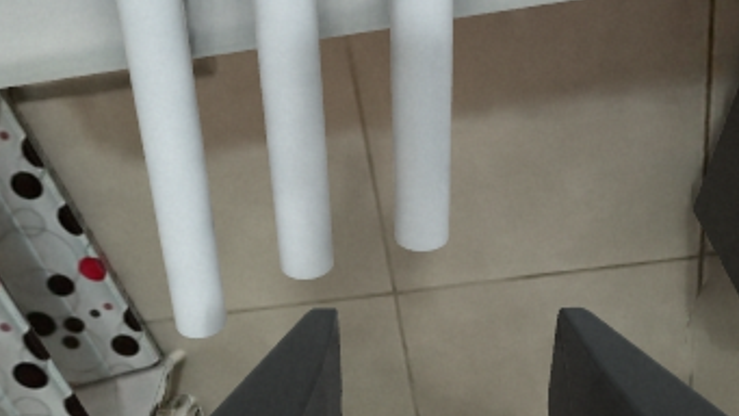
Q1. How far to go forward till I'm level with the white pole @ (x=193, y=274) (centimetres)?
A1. 6.5 centimetres

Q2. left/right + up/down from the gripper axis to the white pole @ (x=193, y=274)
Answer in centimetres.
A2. 4.6 centimetres to the left / 3.6 centimetres down

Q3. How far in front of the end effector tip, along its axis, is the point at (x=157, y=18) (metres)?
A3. 0.066 metres

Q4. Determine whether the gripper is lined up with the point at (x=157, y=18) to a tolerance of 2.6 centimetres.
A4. no

